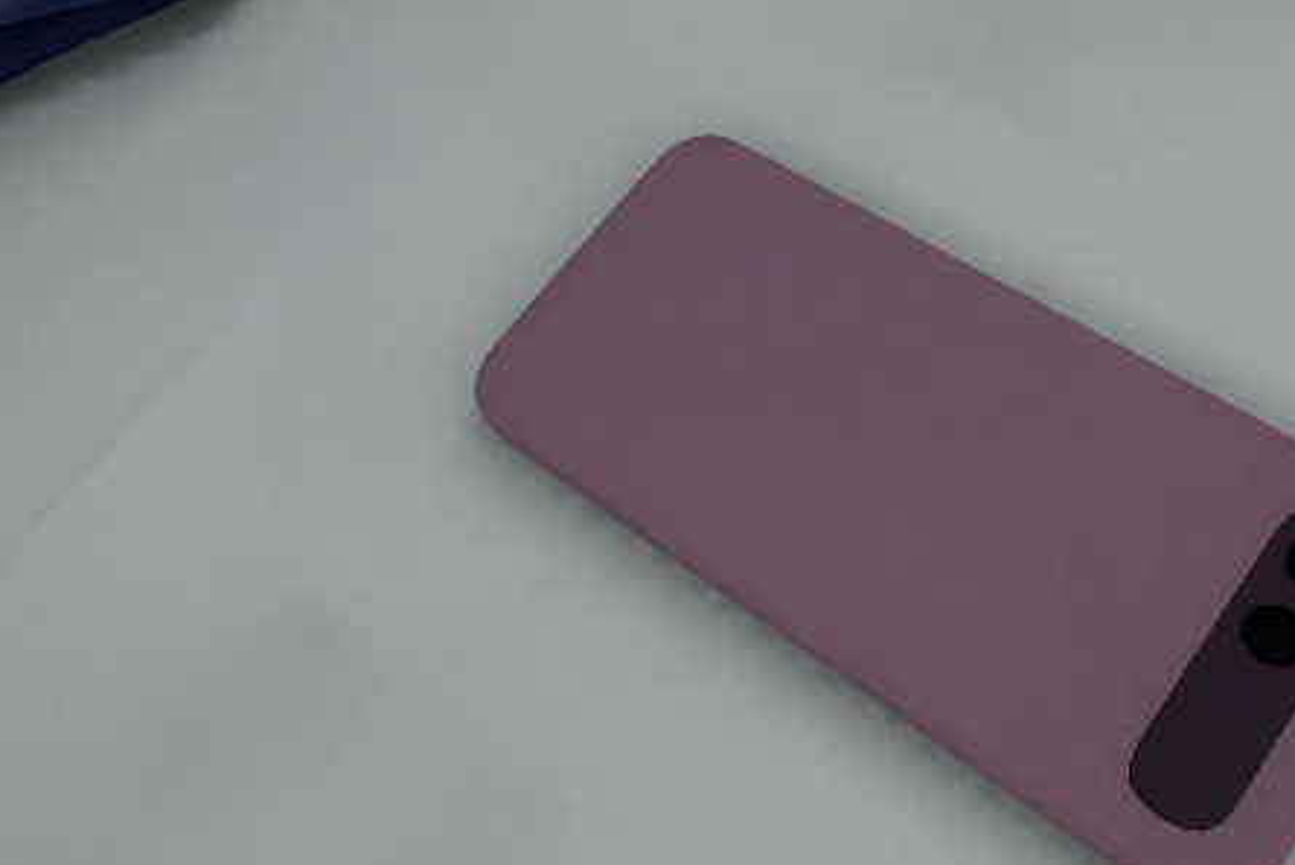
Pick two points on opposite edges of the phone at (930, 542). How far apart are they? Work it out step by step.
Real span: about 7.6 cm
Edges: (840, 678), (1077, 323)
Span in the image = sqrt((1077 - 840)^2 + (678 - 323)^2) = 427 px
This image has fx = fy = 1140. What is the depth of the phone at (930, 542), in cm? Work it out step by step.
Depth = focal length * real span / span in the image = 1140 * 7.6 / 427 = 20.3 cm
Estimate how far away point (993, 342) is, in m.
0.203
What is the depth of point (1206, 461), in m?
0.190
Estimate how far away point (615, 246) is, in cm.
22.2
